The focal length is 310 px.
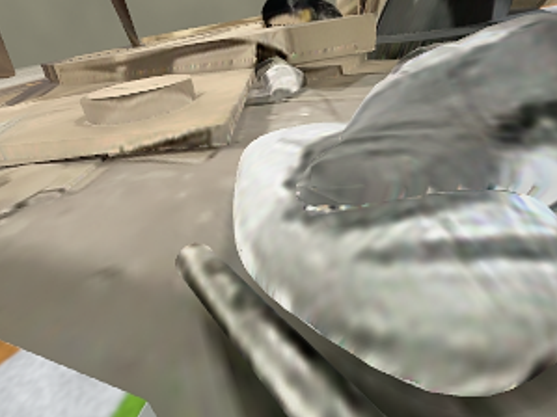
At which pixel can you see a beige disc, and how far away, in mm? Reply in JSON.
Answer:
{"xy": [131, 99], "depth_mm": 246}

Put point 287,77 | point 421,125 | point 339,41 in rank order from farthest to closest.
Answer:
point 339,41
point 287,77
point 421,125

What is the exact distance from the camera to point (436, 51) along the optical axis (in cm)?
13.5

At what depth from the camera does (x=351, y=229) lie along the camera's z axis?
0.276ft

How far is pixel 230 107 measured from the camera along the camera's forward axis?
262mm

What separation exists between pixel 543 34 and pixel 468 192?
77mm

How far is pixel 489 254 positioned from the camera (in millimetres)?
79

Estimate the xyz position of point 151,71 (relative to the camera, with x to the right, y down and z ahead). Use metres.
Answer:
(-0.219, -0.232, 0.490)

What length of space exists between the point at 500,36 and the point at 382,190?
95 millimetres

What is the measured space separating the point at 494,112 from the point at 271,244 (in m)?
0.08

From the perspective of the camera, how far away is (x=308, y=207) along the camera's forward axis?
0.09 meters

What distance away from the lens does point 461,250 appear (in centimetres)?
7.9

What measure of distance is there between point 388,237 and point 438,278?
0.045 feet

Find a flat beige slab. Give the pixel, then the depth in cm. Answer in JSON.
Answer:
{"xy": [159, 133], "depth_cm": 22.6}

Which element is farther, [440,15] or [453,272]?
[440,15]

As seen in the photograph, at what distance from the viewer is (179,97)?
27.4 cm

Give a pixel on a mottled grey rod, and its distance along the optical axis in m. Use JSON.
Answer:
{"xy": [343, 410], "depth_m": 0.058}

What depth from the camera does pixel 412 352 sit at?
7.0cm

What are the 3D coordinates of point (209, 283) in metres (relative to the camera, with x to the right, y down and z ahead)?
(-0.021, 0.022, 0.087)

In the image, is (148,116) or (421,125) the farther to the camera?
(148,116)
